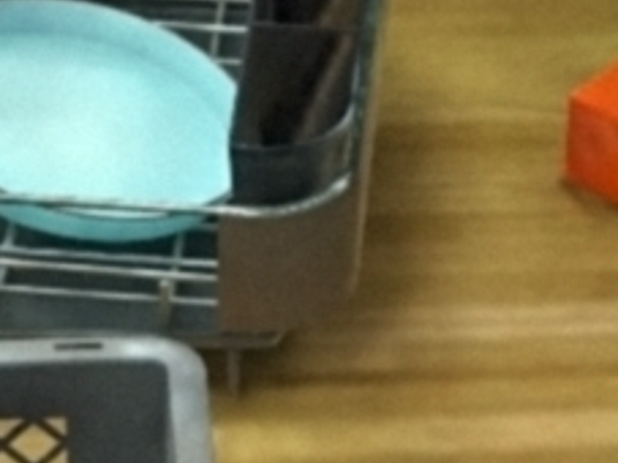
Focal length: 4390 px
How far is the cutlery caddy at x=276, y=118 away from the spot at x=140, y=115 in metres? Round it. Just the number.
0.1
Work out how far the spot at x=34, y=17 is from the camera's viewpoint. Report lengths in metres. Round it. Just the number.
2.3
For this image, determine the depth of the orange cube at x=608, y=156. Report lengths in metres. Round it. Just the number.
2.3
